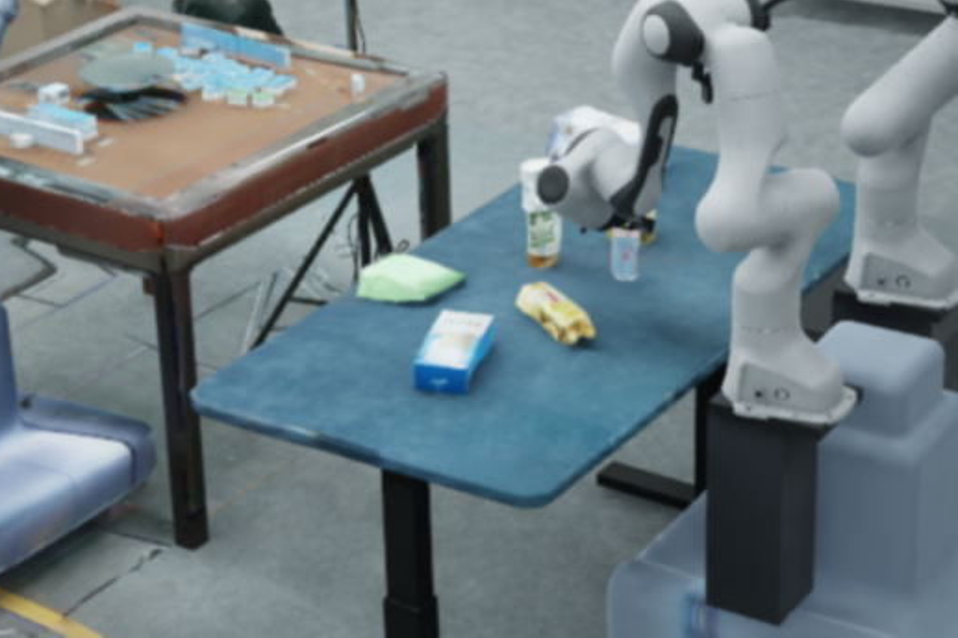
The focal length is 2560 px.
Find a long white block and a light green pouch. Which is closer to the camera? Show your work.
Long white block: at (58, 136), depth ≈ 555.9 cm
Light green pouch: at (377, 277), depth ≈ 473.1 cm
Compare the depths: 473.1 < 555.9
Closer: light green pouch
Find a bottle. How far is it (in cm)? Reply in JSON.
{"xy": [543, 249], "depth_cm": 481.8}
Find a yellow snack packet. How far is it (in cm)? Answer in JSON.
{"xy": [562, 314], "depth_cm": 453.4}
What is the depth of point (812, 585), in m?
4.472
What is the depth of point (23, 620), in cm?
521.6
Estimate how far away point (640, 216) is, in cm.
445.8
